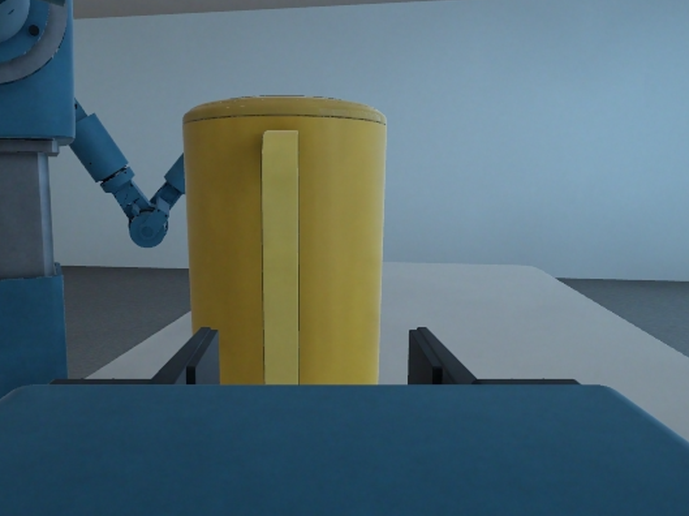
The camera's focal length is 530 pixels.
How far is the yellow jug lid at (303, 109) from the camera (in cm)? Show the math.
True size: about 12.3 cm
Edges: (190, 109), (378, 110)
Size in pixels = sqrt((378 - 190)^2 + (110 - 109)^2) = 188 px
Depth = focal length * true size / size in pixels = 530 * 12.3 / 188 = 34.7 cm
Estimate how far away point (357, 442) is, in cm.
9.2
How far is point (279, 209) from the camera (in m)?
0.278
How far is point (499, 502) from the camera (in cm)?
7.5
